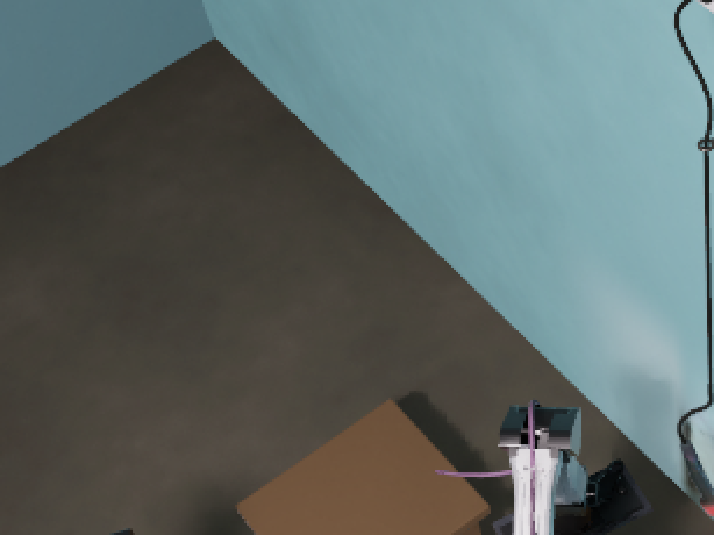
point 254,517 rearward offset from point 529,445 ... 68 centimeters
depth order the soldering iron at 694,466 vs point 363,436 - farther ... point 363,436
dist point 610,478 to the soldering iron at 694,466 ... 16 centimeters
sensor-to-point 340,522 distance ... 258 centimeters
